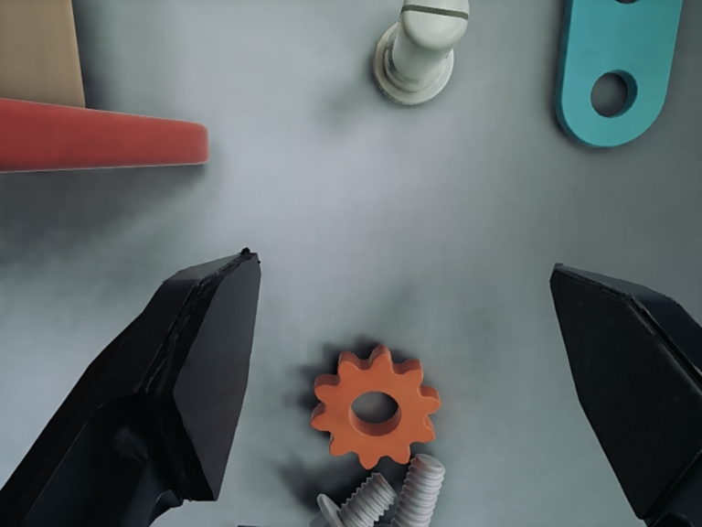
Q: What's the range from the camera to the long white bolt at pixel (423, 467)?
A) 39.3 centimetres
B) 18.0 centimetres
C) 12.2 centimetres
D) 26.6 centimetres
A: B)
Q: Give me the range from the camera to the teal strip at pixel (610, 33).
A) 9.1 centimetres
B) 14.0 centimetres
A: B)
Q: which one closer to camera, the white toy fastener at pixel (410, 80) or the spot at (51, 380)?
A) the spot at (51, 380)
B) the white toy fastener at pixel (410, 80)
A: B)
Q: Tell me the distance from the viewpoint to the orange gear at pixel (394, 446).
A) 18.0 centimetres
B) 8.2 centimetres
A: A)
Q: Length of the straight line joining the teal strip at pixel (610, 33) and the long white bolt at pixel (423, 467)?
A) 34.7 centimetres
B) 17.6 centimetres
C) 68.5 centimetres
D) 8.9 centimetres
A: B)
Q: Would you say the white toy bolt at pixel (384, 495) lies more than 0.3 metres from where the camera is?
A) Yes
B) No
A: B)
